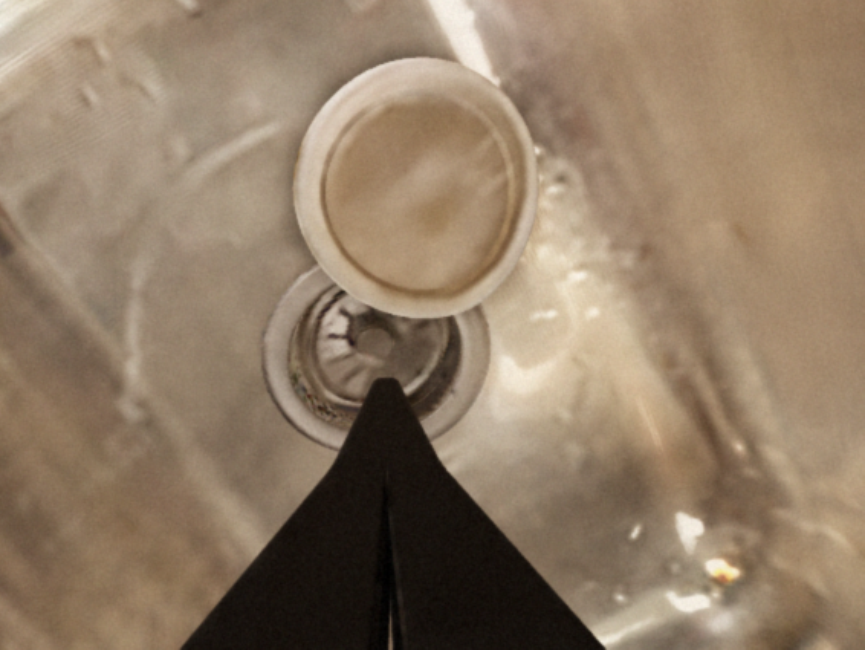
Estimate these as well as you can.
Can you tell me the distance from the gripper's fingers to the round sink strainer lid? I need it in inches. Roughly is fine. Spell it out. Four inches
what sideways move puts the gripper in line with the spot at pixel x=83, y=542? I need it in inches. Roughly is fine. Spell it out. Left five inches
